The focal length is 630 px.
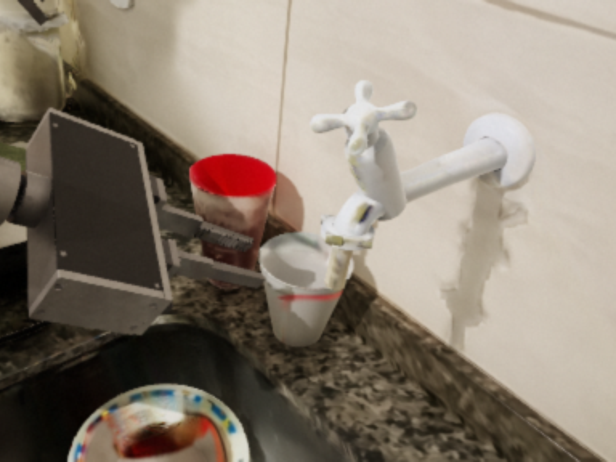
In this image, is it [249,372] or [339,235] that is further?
[249,372]

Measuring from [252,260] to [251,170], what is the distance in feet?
0.318

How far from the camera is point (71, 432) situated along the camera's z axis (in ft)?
2.091

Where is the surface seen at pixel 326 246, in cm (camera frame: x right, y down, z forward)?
(1.9, 1.5, 63.0)

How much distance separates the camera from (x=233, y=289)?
2.277ft

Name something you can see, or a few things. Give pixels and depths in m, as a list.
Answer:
- white container (53, 21): 0.909 m
- white tap cross handle (364, 111): 0.336 m

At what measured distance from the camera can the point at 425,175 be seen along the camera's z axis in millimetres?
410

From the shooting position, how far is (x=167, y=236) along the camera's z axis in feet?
2.509

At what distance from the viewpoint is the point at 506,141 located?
1.490 feet

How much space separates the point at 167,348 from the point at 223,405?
0.279 ft

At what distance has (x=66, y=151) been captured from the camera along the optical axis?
0.440 m

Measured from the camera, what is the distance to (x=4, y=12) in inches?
33.84

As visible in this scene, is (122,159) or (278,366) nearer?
(122,159)

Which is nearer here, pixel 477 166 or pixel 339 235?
pixel 339 235

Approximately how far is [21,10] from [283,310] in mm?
602

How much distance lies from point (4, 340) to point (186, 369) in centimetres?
18.7

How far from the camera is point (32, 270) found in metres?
0.397

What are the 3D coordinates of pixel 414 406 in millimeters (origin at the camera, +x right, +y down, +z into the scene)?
(99, 162, 581)
